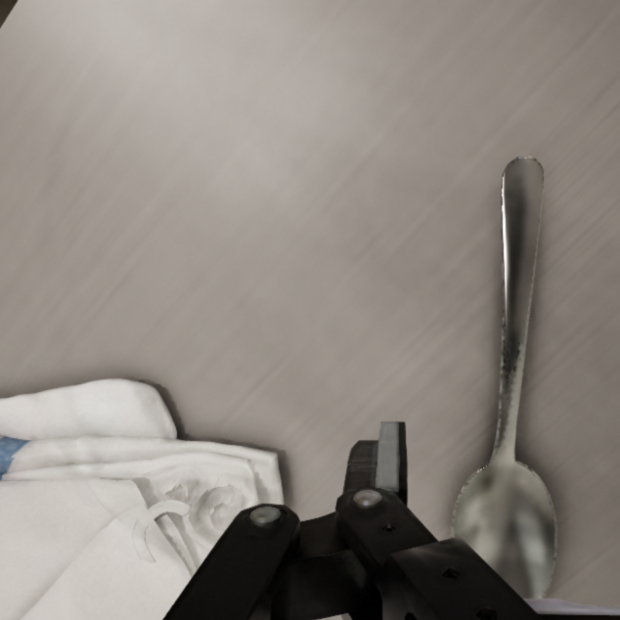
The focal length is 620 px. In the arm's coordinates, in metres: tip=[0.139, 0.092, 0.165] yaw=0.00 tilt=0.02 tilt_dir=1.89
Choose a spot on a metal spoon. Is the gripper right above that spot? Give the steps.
Metal spoon: pixel (517, 551)
Spot straight below the gripper: (481, 363)
Error right in the image ≈ 0.019 m
Error up in the image ≈ -0.079 m
Image right, in the arm's axes = (cos(yaw), sin(yaw)) = (cos(0.00), sin(0.00)) = (1.000, 0.000)
Image up, in the arm's axes = (-sin(yaw), cos(yaw)) = (0.000, 1.000)
Move = error right × image right + error up × image up = 0.019 × (1.000, 0.000) + (-0.079) × (0.000, 1.000) = (0.019, -0.079) m
New position = tip + move = (0.139, 0.092) + (0.019, -0.079) = (0.158, 0.013) m
Distance to move = √(0.019² + (-0.079)²) = 0.081 m
Lined up (within 0.02 m)? 0.081 ≥ 0.02, so no
